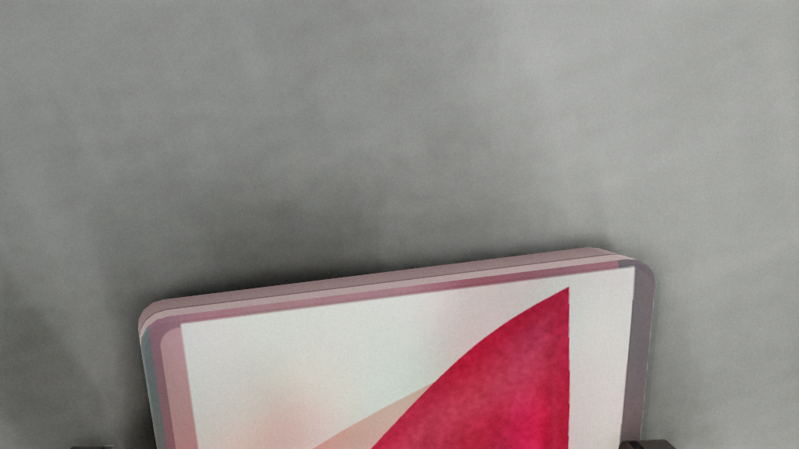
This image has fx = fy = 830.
Input: How should I move, left or right, to get my gripper in line with the spot at 775,355? Answer in a sentence.
Output: Relative to my fingers, the spot at 775,355 is on my right.
Input: Lateral shift needed to align the end effector with the spot at 712,330? Measure in centimeters. Answer in a sentence.
Output: The lateral move that lines the hand up with the spot at 712,330 is 6.2 centimeters right.
Input: By how much, and which way, is the spot at 783,317 off to the side of the gripper? Measure in centimeters. Answer in a sentence.
Output: The arm's lateral step to align the jaws with the spot at 783,317 is 7.6 centimeters right.
Input: How far should the end effector advance along its axis to be level with the spot at 783,317? Measure in centimeters. Answer in a sentence.
Output: The axial distance from the jaws to the spot at 783,317 is 0.6 centimeters.
Input: How much does the wrist need to advance for the fingertips to be even with the spot at 775,355? Measure in centimeters. Answer in a sentence.
Output: Along the tool axis, the spot at 775,355 sits beyond the tool tip by 0.7 centimeters.
